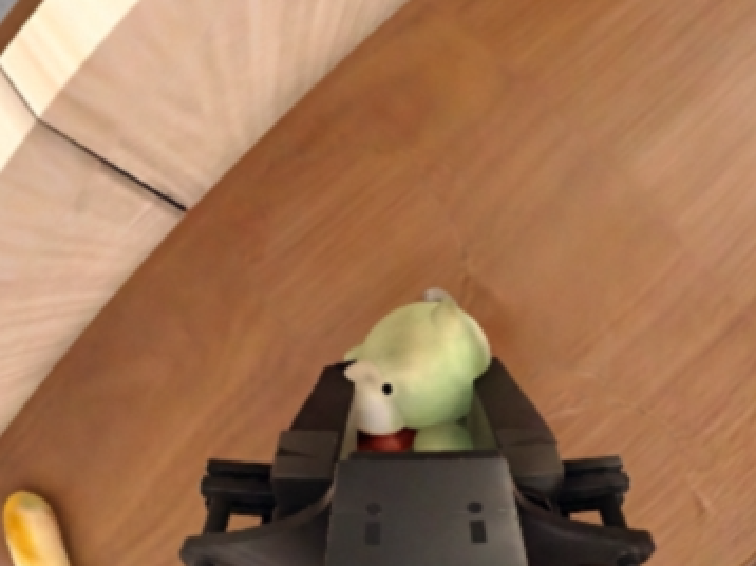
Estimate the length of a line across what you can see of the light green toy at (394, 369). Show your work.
Actual span ≈ 3.7 cm
Endpoints: (344, 369), (485, 369)
Span in pixels = 485 - 344 = 141 px
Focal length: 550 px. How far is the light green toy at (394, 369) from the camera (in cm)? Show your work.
Depth = focal length × actual span / span in pixels = 550 × 3.7 / 141 = 14.4 cm
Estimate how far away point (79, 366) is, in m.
0.221
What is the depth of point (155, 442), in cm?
22.5
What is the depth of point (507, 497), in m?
0.075
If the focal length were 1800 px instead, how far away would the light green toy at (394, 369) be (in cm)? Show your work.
Depth = focal length × actual span / span in pixels = 1800 × 3.7 / 141 = 47.2 cm
